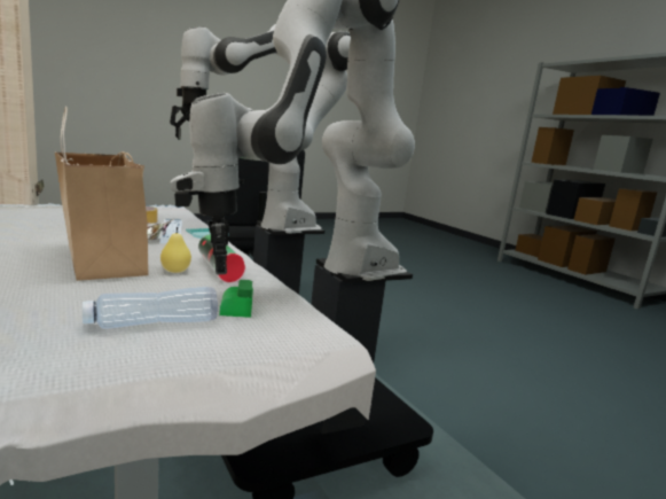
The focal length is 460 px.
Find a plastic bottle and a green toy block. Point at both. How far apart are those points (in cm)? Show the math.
Plastic bottle: pixel (114, 317), depth ≈ 77.7 cm
Green toy block: pixel (237, 295), depth ≈ 89.0 cm
Offset across the image ≈ 20.2 cm
Depth offset = 89.0 - 77.7 = 11.3 cm
Total distance = √(offset across the image² + depth offset²) = √(20.2² + 11.3²) = 23.1 cm
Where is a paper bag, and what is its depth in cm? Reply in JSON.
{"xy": [107, 201], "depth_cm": 99.5}
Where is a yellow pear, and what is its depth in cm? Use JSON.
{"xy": [179, 252], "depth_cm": 109.4}
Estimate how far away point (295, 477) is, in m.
1.295
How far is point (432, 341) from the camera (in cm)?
256.9
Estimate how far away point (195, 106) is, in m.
0.839
